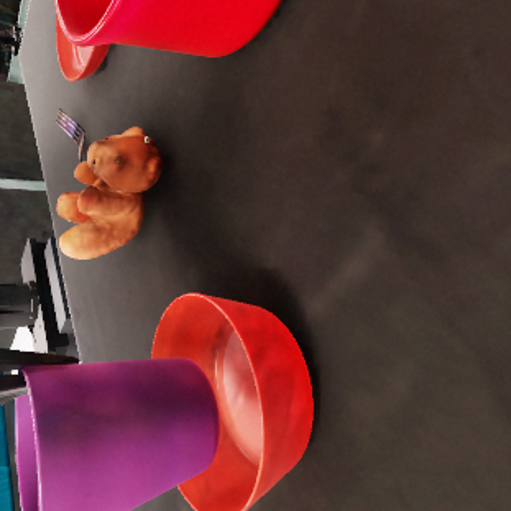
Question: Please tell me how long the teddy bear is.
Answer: That's around 0.117 meters.

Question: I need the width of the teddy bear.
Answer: The teddy bear: about 0.071 meters.

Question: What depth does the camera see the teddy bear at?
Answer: Depth: 0.365 meters.

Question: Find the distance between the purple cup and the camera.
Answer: Approximately 0.184 meters.

